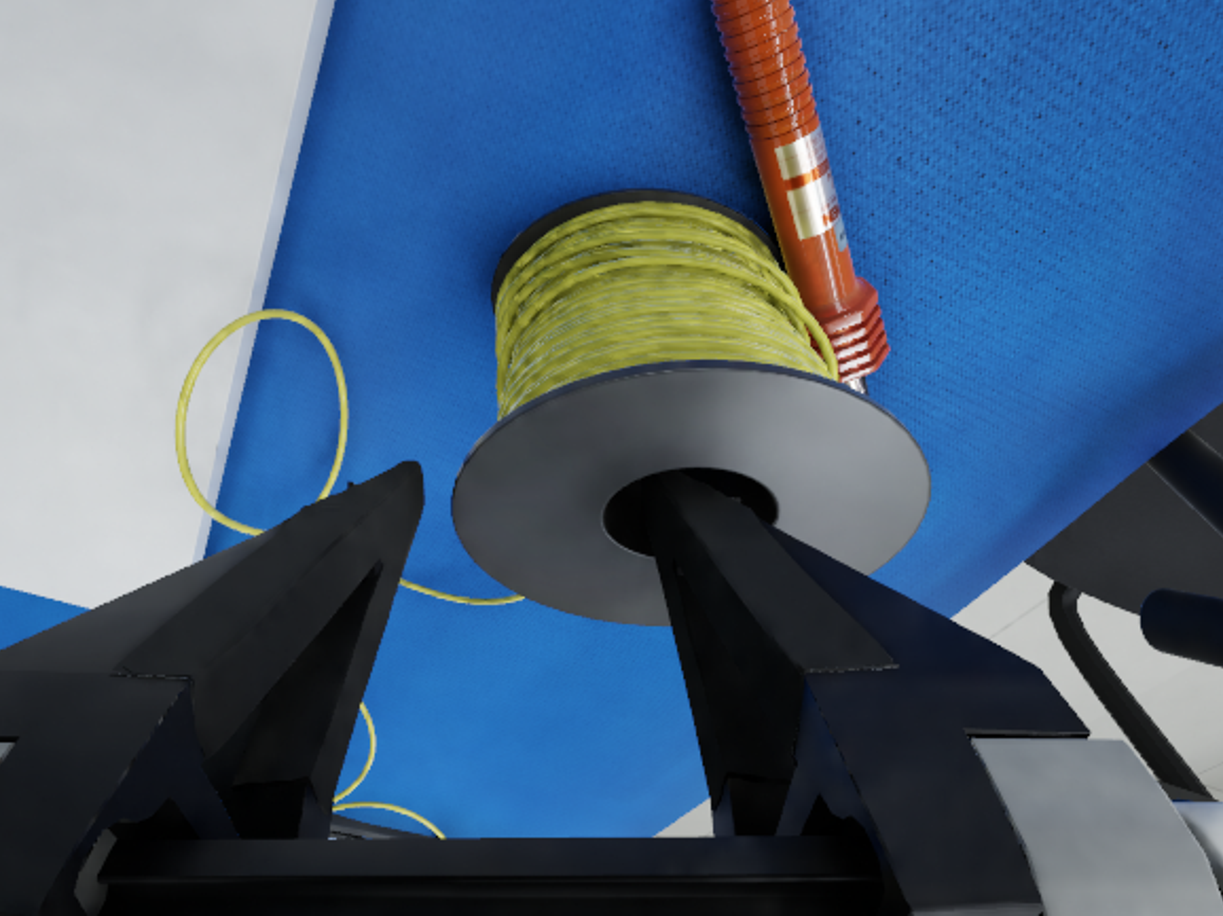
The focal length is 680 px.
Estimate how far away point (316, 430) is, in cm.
24.3
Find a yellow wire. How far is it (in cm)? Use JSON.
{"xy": [178, 443], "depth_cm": 18.0}
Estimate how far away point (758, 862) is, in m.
0.063
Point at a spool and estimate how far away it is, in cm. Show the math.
Location: (604, 322)
Edge pixels: (497, 378), (926, 459)
Apparent size = sqrt((926 - 497)**2 + (459 - 378)**2) = 437 px
Actual size ~ 8.5 cm
Depth = focal length * actual size / apparent size = 680 * 8.5 / 437 = 13.2 cm
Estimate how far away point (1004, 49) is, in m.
0.169
